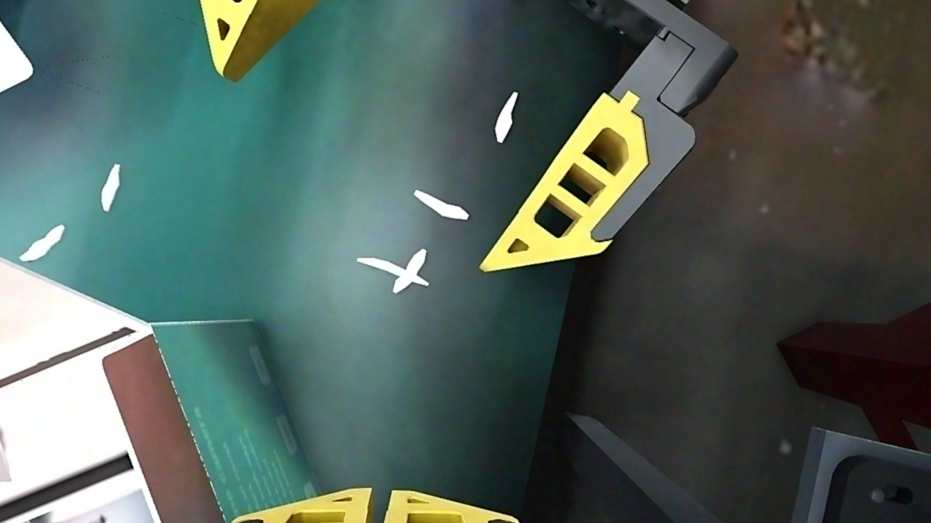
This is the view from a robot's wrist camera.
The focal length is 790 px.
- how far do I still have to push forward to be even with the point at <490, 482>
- 9.7 centimeters
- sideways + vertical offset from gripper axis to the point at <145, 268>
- Left by 9.6 centimeters and up by 1.9 centimeters
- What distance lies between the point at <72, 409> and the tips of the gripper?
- 8.4 centimeters
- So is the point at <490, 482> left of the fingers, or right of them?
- Right
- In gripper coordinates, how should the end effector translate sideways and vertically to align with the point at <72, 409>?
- Left by 7.9 centimeters and up by 1.5 centimeters
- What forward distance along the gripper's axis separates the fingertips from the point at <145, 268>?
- 13.1 centimeters
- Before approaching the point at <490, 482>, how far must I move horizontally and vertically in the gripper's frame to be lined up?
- Right by 3.4 centimeters and down by 5.2 centimeters
